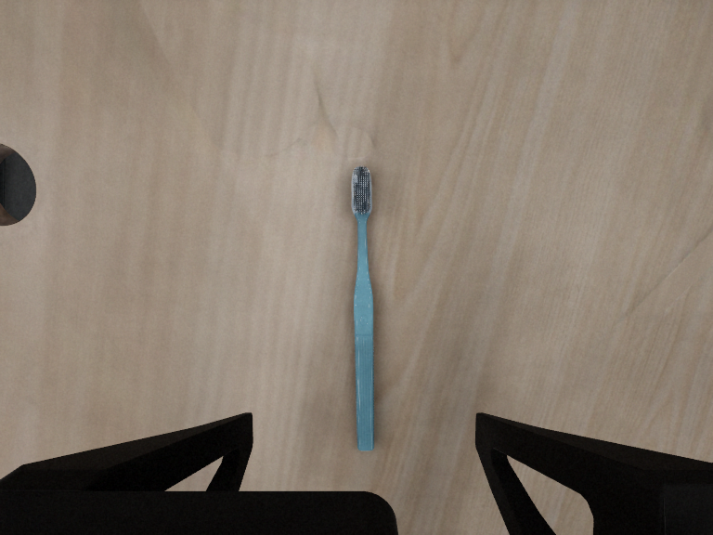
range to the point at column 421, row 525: 23 cm
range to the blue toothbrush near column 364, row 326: 20 cm
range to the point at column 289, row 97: 19 cm
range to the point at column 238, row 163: 19 cm
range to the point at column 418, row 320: 21 cm
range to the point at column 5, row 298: 21 cm
